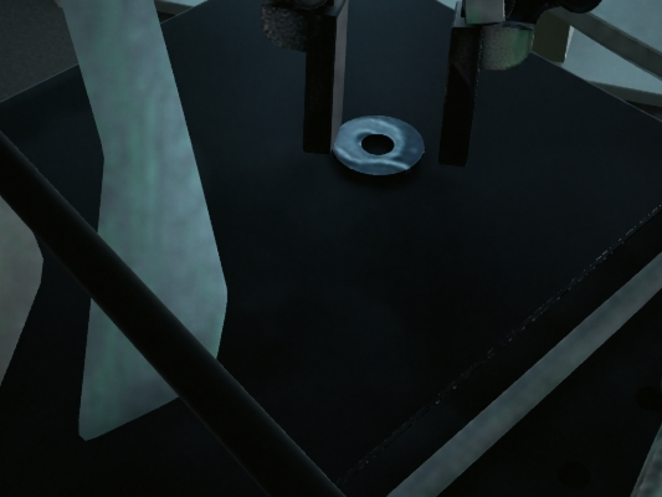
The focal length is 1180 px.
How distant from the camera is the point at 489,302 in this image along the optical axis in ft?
0.924

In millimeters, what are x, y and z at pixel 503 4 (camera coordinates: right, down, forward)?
(39, -55, 265)

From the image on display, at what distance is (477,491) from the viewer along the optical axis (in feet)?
0.713

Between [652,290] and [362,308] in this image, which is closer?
[652,290]

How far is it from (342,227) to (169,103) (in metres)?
0.126

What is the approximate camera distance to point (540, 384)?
0.223 metres

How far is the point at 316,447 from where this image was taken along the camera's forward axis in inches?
9.88

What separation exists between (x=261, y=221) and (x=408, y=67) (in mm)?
78

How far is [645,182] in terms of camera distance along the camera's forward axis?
0.313 meters

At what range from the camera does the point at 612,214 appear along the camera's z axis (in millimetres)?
304

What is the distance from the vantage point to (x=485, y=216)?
0.303m

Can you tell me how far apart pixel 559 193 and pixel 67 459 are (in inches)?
5.62

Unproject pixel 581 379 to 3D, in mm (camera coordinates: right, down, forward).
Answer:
(50, 26, 235)

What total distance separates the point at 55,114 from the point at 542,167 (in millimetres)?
134

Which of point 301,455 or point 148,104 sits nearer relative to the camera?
point 301,455

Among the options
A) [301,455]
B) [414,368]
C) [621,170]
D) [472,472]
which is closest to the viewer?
[301,455]

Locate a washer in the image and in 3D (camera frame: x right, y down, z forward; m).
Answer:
[376,128], at (0.013, -0.033, 0.324)

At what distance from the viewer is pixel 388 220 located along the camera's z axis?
11.85 inches
